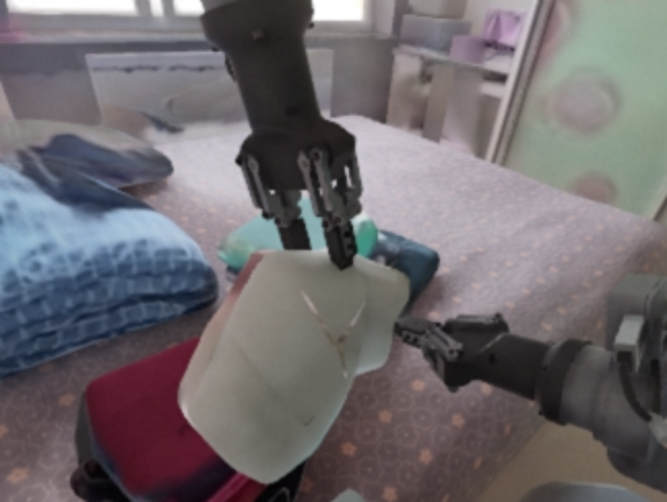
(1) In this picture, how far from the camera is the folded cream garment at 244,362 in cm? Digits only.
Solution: 29.1
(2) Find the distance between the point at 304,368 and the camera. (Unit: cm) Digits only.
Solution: 31.1
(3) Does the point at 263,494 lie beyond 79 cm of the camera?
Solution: No
